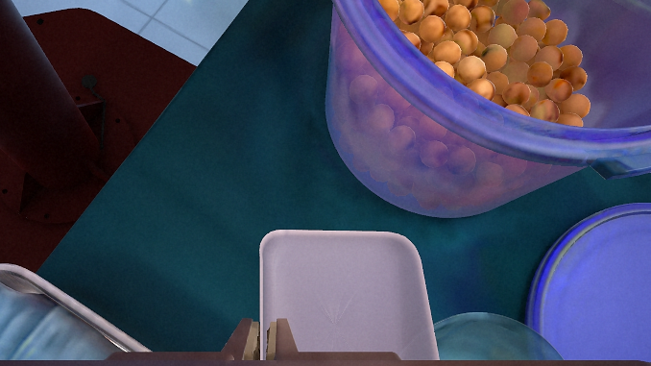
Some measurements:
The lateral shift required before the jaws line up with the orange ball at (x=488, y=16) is 14.1cm to the right.
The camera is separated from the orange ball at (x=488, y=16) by 35.1cm.
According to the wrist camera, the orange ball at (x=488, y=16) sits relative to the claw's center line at 17.3cm up.
